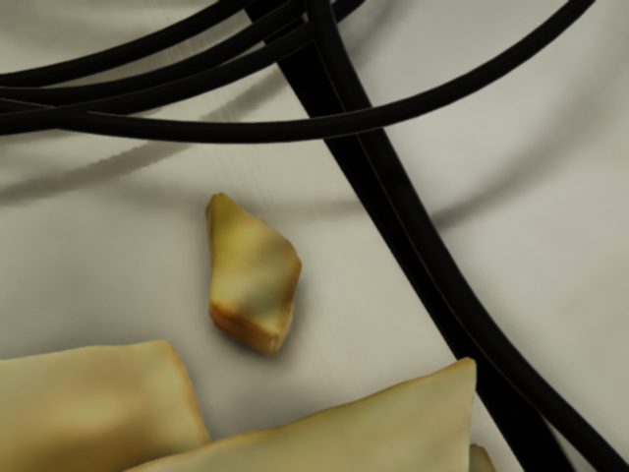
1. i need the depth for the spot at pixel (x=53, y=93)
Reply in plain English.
Depth: 405 mm.
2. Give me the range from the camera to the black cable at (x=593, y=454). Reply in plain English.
About 384 mm from the camera.
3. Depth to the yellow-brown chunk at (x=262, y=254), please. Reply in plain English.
Its depth is about 391 mm.
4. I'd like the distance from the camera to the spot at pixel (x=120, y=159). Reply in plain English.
The camera is 411 mm from the spot at pixel (x=120, y=159).
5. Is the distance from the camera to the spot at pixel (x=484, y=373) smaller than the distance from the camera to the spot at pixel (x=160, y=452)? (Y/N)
N.
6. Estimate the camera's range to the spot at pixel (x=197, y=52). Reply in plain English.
Close to 427 mm.
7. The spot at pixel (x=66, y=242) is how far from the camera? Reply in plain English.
Around 400 mm.
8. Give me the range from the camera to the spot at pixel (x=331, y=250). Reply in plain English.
407 mm, roughly.
